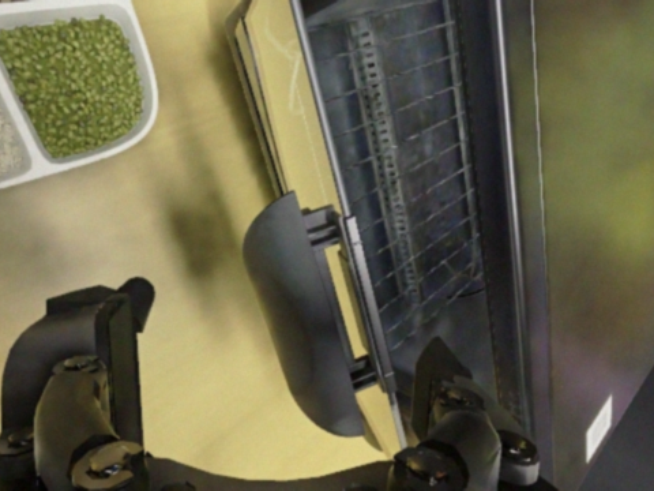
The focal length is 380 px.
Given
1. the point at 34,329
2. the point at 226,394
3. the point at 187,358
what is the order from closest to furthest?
the point at 34,329 < the point at 187,358 < the point at 226,394

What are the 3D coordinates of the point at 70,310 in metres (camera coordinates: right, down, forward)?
(-0.063, 0.016, 0.088)

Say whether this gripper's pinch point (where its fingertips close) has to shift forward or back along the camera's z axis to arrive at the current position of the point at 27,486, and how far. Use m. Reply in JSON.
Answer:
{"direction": "back", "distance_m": 0.070}

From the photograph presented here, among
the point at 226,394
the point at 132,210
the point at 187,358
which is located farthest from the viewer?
the point at 226,394

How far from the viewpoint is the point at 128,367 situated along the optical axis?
10.0cm

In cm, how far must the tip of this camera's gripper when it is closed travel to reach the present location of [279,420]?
25.5

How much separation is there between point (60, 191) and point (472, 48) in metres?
0.229

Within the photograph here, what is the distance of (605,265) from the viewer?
0.763 ft

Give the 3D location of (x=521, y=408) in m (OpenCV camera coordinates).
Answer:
(0.095, 0.081, 0.203)

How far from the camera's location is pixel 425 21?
1.184 feet

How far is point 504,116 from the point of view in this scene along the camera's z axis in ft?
0.482

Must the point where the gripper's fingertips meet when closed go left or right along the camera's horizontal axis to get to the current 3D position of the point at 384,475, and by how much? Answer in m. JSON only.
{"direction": "right", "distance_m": 0.024}

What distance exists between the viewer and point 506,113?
0.146 metres

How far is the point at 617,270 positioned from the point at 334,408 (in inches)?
7.57

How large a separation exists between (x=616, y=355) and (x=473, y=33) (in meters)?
0.243

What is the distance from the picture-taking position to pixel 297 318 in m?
0.155

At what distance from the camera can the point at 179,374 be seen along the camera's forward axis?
11.21 inches

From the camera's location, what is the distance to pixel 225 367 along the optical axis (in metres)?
0.311

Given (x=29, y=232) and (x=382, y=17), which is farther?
(x=382, y=17)

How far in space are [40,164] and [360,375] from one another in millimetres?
200

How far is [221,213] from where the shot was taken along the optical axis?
0.289 m

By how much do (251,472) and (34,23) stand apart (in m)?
0.371

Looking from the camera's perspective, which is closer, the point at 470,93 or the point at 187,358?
the point at 470,93

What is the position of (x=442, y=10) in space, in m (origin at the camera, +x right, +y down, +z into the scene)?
(0.103, -0.216, 0.367)

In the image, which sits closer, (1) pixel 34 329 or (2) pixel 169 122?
(1) pixel 34 329

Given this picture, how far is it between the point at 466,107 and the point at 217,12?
201 millimetres

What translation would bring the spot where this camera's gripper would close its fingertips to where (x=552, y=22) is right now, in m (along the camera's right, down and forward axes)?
(0.099, -0.122, 0.016)
